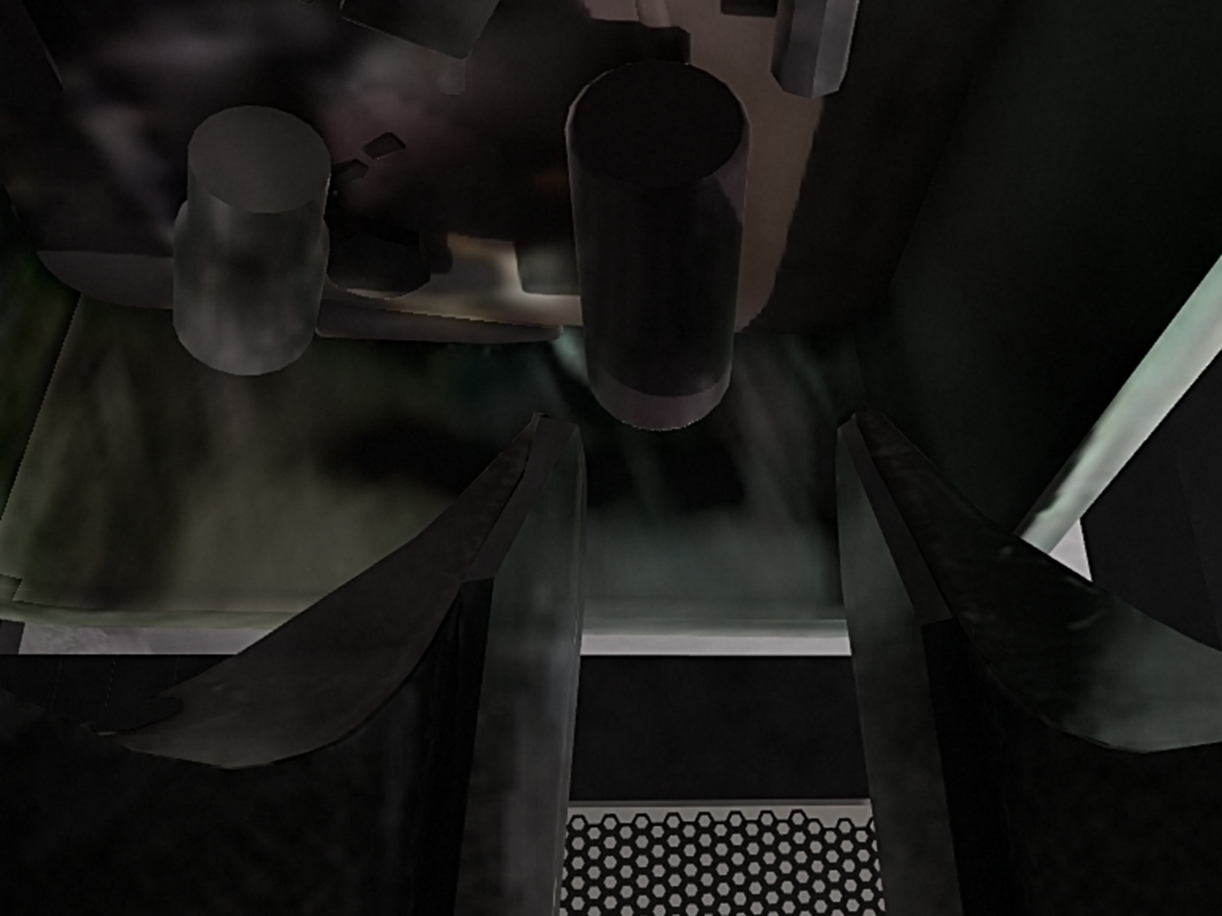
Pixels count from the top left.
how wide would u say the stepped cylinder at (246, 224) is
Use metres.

0.016

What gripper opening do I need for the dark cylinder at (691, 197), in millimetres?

17

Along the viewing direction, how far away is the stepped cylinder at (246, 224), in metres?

0.130

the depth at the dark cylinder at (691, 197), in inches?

4.9

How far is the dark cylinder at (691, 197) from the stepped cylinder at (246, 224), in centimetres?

4.4

